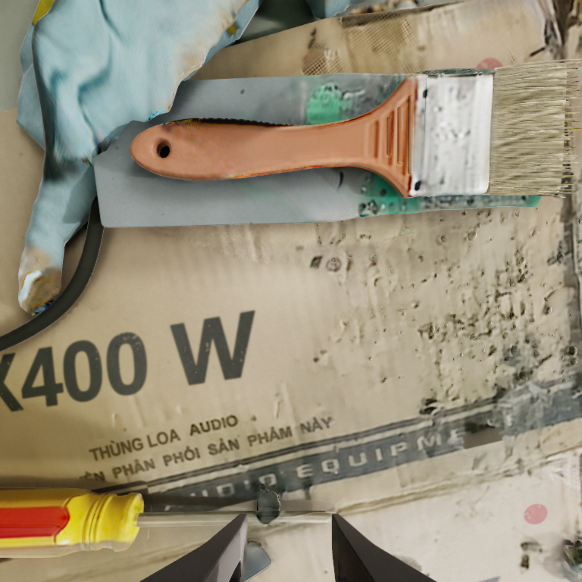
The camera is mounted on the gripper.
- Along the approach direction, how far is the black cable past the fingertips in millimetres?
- 10 mm
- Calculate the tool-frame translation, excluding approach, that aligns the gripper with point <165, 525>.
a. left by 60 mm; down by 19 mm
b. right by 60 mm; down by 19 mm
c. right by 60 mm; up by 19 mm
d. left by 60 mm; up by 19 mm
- a
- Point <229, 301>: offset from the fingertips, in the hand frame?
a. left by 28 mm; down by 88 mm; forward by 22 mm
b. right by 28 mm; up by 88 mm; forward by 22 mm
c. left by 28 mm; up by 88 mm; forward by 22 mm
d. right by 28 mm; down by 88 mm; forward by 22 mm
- c
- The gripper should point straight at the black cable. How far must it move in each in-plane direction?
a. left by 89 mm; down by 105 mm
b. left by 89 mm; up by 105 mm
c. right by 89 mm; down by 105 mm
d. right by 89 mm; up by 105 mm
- b
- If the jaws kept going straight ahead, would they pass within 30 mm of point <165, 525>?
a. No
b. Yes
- a
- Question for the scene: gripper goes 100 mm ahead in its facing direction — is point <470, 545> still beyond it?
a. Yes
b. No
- b
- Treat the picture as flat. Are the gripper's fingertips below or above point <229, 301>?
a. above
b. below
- b
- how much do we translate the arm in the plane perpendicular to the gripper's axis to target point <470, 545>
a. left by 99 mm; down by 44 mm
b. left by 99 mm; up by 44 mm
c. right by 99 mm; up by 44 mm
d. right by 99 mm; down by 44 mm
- d
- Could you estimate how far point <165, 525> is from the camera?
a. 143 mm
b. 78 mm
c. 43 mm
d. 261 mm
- a
